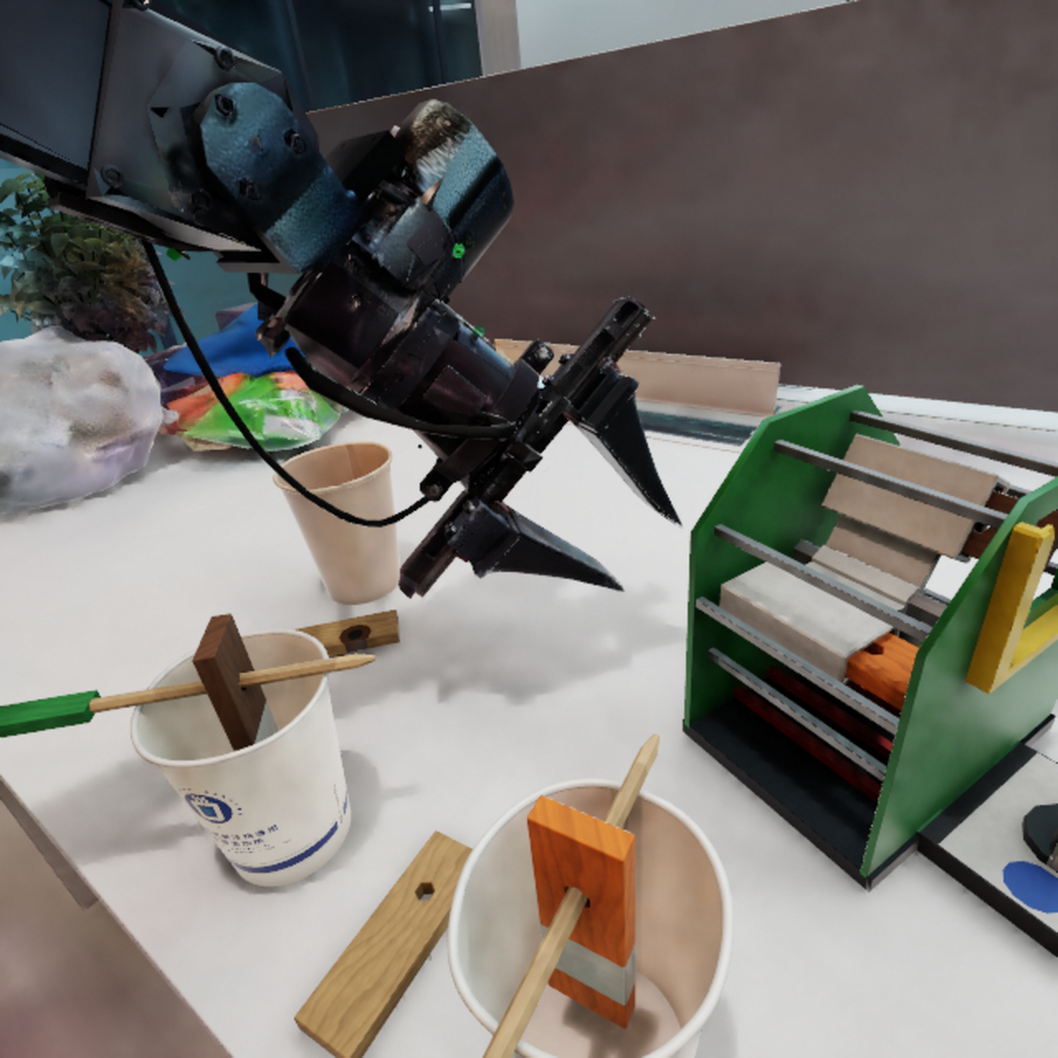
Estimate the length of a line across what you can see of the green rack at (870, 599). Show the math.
True span ≈ 20.3 cm
Endpoints: (870, 396), (870, 891)
Span in the image = 891 - 396 = 495 px
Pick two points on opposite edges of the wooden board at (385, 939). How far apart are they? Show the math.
True span ≈ 2.6 cm
Endpoints: (365, 924), (421, 966)
Span in the image = √((421 - 365)² + (966 - 924)²) = 70 px
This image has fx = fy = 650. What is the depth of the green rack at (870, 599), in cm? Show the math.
Distance = focal length × true span / span in the image = 650 × 20.3 / 495 = 26.7 cm
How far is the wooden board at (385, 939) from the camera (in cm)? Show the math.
Distance = focal length × true span / span in the image = 650 × 2.6 / 70 = 24.1 cm
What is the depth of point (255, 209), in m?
0.215
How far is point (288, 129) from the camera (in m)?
0.216
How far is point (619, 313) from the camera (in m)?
0.303
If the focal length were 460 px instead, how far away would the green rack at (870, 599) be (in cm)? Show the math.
Distance = focal length × true span / span in the image = 460 × 20.3 / 495 = 18.9 cm
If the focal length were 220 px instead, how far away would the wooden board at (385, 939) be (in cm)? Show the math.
Distance = focal length × true span / span in the image = 220 × 2.6 / 70 = 8.2 cm
